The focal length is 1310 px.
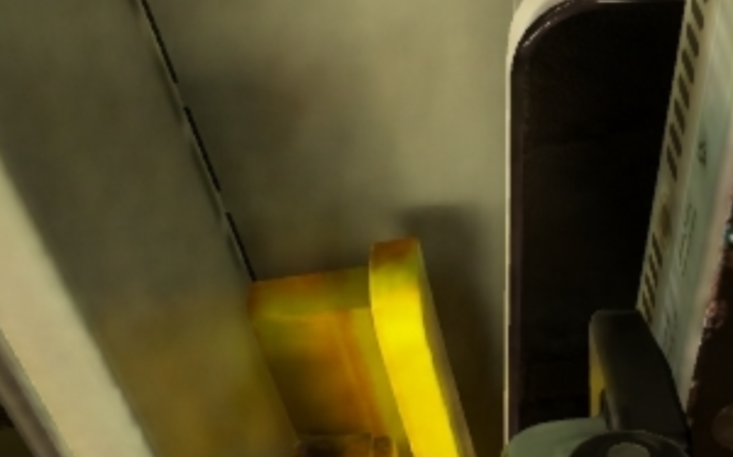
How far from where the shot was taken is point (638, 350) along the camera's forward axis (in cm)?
14.8

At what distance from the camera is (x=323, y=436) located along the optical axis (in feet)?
0.744

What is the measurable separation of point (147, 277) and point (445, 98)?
5.4 centimetres

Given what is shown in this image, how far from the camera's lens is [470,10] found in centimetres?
18.9

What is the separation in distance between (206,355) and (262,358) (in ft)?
0.095

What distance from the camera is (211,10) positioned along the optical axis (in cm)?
19.2

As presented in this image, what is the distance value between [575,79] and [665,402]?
0.048 metres

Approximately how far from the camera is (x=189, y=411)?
0.587ft

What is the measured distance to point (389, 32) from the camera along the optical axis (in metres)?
0.192

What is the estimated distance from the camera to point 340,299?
0.693 ft

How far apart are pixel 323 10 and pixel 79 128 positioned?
1.80 inches

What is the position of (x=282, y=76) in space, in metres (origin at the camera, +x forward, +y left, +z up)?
(0.198, 0.012, 0.022)

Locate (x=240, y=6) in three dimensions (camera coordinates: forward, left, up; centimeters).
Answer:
(19.1, 1.8, 3.1)

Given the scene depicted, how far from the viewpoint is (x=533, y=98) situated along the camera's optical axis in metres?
0.168

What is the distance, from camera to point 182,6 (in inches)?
7.54

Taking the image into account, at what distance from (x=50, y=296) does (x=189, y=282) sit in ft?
0.137

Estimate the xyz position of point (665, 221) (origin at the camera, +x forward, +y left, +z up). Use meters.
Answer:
(0.146, -0.034, 0.001)
